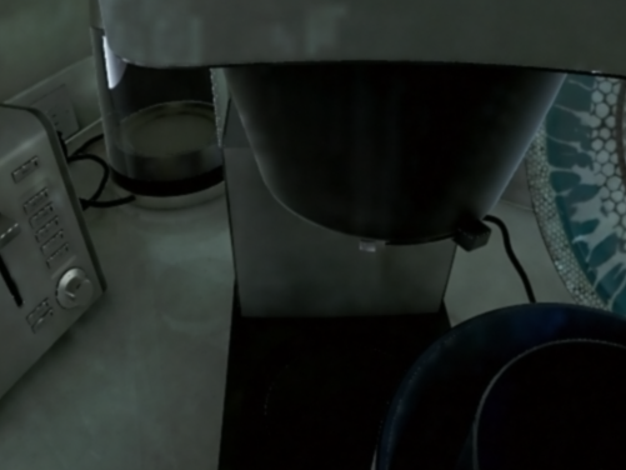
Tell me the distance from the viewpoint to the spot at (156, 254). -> Approximately 20.5 in
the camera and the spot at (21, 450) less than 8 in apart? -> Nope
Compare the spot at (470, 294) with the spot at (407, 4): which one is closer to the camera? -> The spot at (407, 4)
